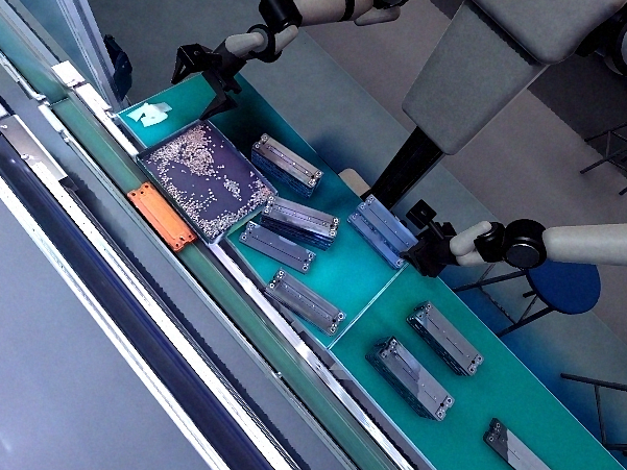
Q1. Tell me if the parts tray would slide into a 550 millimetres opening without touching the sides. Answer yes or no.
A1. yes

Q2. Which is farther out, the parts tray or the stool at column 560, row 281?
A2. stool

